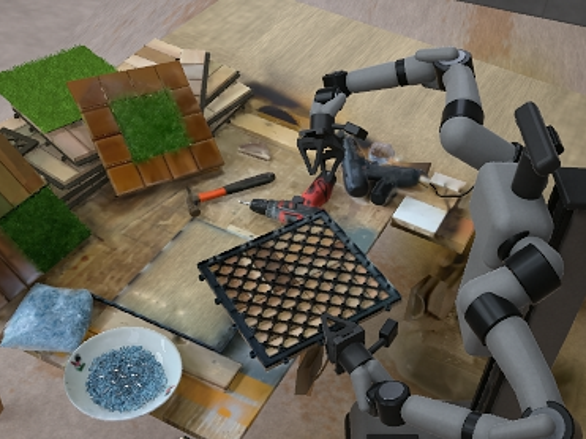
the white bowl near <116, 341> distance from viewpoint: 1.56 meters.
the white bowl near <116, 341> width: 0.22 meters.
